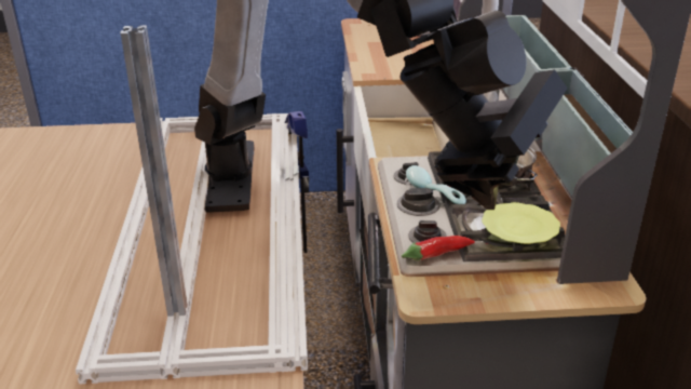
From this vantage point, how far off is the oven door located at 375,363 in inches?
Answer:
50.1 inches
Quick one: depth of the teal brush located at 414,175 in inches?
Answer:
40.7 inches
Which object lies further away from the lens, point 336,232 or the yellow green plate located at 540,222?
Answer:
point 336,232
